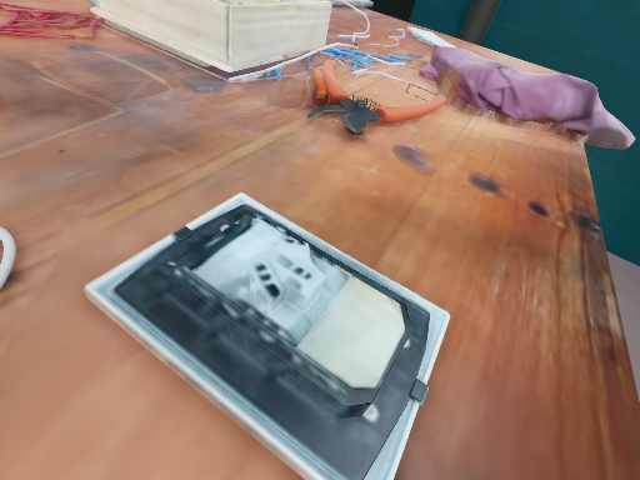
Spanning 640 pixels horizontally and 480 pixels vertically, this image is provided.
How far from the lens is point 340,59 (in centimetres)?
41.4

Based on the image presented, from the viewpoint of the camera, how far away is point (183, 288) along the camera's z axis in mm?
110

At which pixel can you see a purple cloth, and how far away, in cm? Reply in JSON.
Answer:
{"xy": [560, 109], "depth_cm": 35.3}

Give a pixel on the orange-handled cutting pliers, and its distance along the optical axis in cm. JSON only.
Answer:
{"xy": [354, 119], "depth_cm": 25.9}

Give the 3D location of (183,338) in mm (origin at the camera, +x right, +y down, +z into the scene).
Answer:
(-47, 34, 108)

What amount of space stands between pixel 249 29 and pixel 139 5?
113 mm

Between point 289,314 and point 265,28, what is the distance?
0.303 metres

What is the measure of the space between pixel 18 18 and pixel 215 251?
14.52 inches

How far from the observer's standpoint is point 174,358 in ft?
0.343

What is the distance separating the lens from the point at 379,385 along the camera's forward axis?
9.7 cm

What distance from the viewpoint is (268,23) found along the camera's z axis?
0.299 metres

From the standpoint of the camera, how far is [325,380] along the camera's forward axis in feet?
0.310

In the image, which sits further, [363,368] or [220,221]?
[220,221]

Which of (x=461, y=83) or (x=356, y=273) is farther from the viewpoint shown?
(x=461, y=83)

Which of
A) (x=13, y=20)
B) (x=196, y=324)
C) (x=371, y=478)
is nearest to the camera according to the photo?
(x=371, y=478)

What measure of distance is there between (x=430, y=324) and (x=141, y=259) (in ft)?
0.411

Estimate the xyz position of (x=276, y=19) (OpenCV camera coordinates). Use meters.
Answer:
(-0.043, -0.218, 0.307)

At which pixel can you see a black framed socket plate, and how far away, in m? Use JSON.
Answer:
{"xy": [271, 344], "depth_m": 0.099}

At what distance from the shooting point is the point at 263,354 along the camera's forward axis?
0.335 ft

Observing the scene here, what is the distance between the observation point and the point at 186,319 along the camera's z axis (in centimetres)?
11.3
